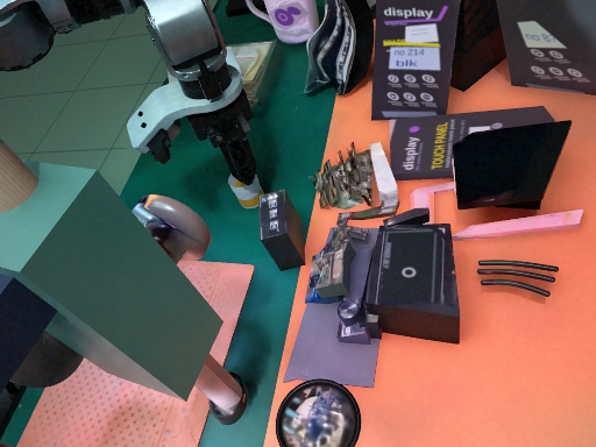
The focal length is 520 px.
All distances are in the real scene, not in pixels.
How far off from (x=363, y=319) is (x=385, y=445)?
3.95 inches

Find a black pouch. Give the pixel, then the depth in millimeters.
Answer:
[334,63], 657 millimeters

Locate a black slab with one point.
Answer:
(497, 167)

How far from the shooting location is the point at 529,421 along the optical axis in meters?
0.394

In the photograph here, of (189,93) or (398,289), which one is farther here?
(189,93)

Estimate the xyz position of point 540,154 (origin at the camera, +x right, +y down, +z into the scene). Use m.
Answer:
(0.221, -0.063, 0.470)

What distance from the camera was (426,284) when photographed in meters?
0.429

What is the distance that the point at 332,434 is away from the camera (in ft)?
1.401

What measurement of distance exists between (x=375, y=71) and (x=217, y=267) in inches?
11.52

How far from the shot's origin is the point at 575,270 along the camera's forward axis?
0.457 meters

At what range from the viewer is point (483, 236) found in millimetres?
498

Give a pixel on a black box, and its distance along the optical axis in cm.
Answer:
[382,295], 43.1 cm

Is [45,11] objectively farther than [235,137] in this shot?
No

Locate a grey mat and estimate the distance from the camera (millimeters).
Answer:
(306, 356), 473 millimeters

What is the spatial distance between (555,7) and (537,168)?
168 millimetres

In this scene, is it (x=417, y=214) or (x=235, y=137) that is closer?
(x=417, y=214)

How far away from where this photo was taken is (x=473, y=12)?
1.891ft

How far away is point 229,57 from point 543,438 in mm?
565

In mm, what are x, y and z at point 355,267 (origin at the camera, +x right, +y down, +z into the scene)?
(56, 42, 499)

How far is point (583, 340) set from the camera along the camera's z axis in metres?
0.420

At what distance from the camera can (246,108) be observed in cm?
51.0
